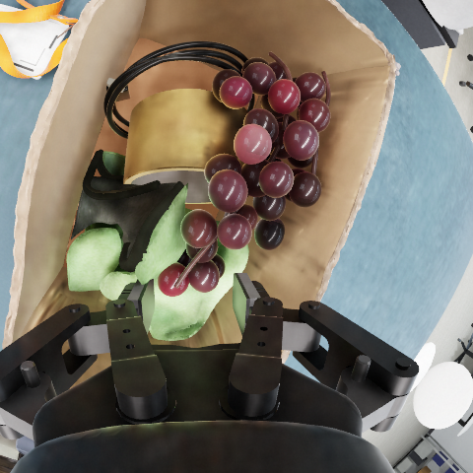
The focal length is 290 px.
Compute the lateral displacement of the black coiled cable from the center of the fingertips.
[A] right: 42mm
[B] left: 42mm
B
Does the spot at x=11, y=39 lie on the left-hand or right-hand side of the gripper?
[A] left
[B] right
A
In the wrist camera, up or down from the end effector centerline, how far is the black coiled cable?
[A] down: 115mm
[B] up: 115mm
B
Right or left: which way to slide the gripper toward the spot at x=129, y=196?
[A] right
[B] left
B
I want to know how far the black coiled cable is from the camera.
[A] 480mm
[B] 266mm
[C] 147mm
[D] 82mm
C
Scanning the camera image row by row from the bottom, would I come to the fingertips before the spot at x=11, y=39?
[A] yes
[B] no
A
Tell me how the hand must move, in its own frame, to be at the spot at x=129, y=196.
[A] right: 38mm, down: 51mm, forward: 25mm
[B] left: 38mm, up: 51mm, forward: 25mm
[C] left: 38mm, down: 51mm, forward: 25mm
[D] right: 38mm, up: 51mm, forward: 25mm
B
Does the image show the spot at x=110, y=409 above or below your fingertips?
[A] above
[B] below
B
